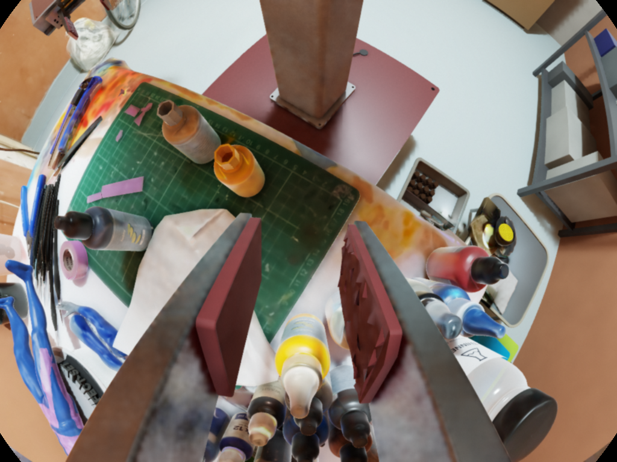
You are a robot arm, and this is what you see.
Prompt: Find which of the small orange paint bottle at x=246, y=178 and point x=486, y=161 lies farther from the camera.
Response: point x=486, y=161

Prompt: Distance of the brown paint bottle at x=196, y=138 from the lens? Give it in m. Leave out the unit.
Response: 0.173

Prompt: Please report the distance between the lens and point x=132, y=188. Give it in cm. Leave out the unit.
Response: 21.6

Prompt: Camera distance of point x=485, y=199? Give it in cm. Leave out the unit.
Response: 66.1

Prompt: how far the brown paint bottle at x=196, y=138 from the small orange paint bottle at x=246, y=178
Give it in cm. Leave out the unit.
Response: 5.5

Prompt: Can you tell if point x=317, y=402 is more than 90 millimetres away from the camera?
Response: yes

